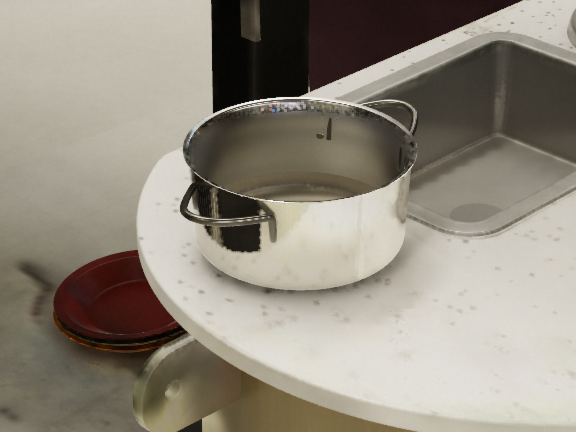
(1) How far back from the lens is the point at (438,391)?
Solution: Approximately 0.936 m
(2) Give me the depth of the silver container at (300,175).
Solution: Approximately 1.109 m
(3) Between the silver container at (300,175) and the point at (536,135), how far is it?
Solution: Approximately 0.266 m
